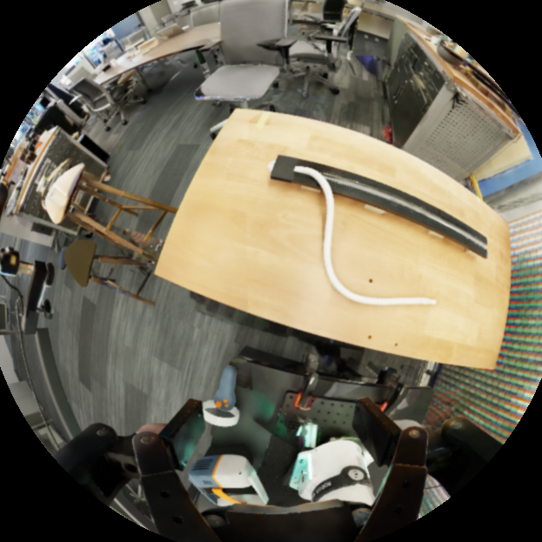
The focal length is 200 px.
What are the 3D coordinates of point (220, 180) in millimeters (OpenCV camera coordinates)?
(-135, -240, 484)

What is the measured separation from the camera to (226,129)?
0.510m

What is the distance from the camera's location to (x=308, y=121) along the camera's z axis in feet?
1.615

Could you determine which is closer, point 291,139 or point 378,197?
point 378,197

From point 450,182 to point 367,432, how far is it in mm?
768

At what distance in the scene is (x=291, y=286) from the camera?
0.436 metres

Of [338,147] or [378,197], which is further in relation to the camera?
[338,147]

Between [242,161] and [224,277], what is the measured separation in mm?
317

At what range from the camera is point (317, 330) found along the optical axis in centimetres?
42.0

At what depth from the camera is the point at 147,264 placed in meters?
1.034

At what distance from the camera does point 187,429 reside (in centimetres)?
6.5

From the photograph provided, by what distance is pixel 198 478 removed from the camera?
0.842ft

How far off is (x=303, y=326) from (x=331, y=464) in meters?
0.328

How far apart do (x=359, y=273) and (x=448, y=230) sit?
0.282m

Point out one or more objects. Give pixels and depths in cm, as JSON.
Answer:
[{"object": "chair", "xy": [263, 44], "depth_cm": 70.9}, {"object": "long black rail", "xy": [357, 189], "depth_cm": 39.5}, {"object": "stool", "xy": [70, 186], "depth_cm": 57.7}, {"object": "headset", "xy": [217, 476], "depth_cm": 25.8}, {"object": "hand controller", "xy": [229, 381], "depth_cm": 39.0}, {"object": "white rope", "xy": [330, 214], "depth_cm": 40.1}]

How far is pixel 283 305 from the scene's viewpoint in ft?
1.420

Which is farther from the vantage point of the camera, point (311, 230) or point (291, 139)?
point (291, 139)

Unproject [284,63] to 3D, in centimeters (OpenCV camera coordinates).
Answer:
(8.7, -137.2, 80.4)
